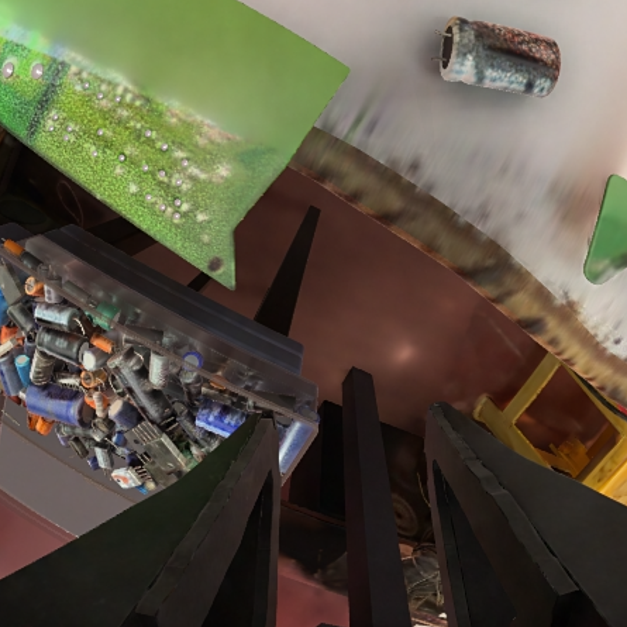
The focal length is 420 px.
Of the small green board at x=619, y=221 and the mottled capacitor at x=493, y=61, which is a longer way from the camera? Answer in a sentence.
From the camera's viewpoint, the farther of the small green board at x=619, y=221 and the mottled capacitor at x=493, y=61 is the small green board.
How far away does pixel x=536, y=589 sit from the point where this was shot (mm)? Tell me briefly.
The camera sees pixel x=536, y=589 at a depth of 35 millimeters.
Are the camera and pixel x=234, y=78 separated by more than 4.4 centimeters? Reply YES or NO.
YES
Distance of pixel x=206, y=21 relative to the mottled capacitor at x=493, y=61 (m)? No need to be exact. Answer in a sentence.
The distance of the mottled capacitor at x=493, y=61 from pixel x=206, y=21 is about 0.07 meters.
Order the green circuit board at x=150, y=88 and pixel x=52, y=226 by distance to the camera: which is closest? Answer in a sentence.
From the camera's viewpoint, the closer of the green circuit board at x=150, y=88 and pixel x=52, y=226 is the green circuit board at x=150, y=88.
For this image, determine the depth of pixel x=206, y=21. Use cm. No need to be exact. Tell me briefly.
The depth of pixel x=206, y=21 is 9 centimeters.
